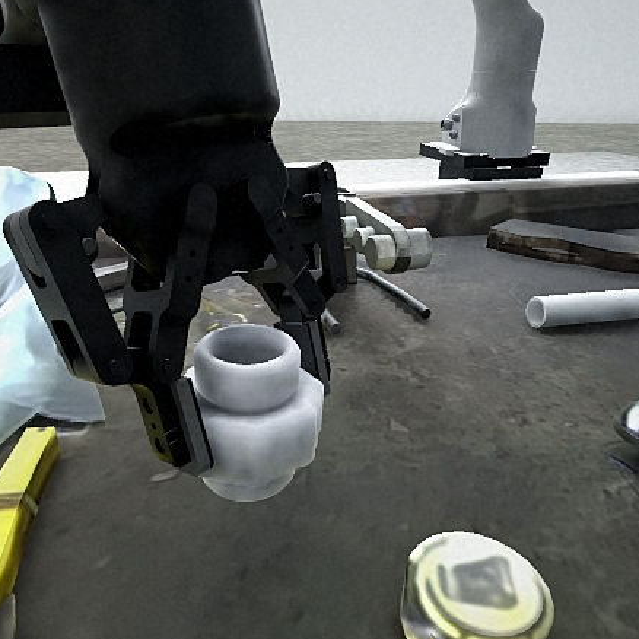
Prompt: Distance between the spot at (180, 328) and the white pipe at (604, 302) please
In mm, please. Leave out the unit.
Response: 510

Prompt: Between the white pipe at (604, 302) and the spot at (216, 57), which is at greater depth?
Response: white pipe at (604, 302)

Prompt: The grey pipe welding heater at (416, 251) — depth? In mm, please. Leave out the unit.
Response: 468

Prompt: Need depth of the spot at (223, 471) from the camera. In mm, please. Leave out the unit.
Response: 195

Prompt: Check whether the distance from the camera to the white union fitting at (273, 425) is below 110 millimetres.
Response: no

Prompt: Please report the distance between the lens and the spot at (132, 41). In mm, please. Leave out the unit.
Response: 151

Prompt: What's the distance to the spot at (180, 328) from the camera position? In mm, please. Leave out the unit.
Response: 177

